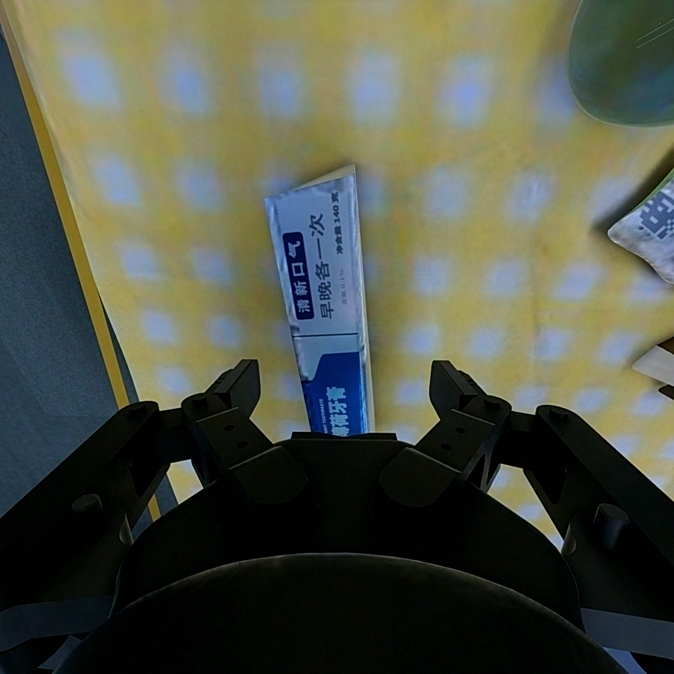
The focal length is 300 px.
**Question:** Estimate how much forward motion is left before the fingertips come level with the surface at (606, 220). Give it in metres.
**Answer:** 0.084

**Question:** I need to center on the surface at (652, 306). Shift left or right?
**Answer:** right

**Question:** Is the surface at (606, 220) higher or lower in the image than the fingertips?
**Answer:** higher

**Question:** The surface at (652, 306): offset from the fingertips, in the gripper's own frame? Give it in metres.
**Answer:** 0.241 to the right, 0.016 up, 0.095 forward

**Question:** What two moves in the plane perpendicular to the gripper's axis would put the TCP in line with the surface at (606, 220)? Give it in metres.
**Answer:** 0.180 to the right, 0.078 up

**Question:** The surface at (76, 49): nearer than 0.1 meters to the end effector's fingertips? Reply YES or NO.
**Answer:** NO

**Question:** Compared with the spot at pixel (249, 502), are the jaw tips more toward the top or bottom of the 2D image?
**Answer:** top

